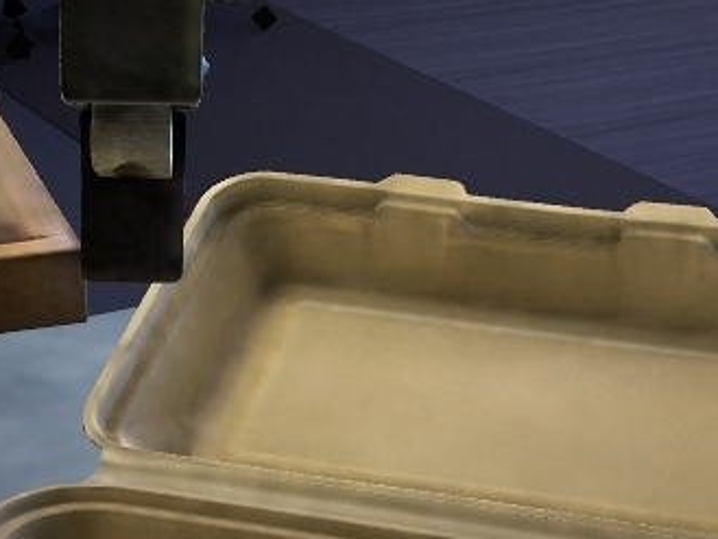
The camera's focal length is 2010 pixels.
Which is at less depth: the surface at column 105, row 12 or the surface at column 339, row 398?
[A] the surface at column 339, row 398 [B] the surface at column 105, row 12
B

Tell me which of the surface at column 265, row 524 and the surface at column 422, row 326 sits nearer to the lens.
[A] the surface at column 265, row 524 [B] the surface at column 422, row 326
A

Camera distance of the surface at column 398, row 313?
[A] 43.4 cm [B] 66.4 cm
B

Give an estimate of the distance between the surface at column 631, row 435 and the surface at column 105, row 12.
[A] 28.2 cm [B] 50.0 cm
A

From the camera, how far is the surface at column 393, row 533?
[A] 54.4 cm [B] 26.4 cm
A

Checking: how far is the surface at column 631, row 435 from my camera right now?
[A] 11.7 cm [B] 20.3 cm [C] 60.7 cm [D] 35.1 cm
C

